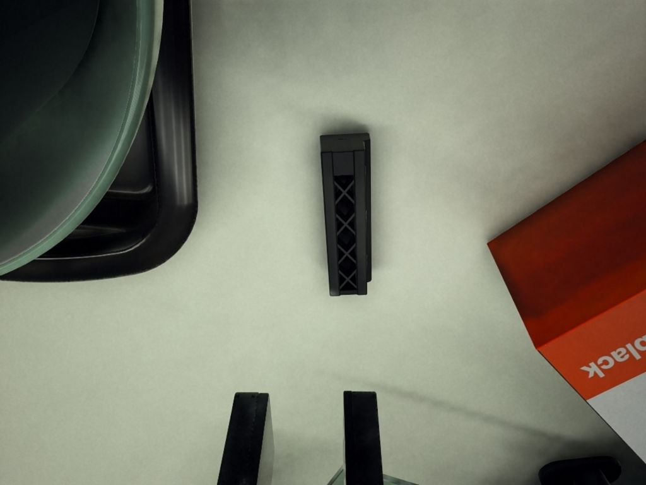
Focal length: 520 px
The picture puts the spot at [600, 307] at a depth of 16 cm.
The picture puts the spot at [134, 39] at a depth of 14 cm.
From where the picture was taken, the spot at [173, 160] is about 17 cm away.
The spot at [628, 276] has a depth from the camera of 16 cm.
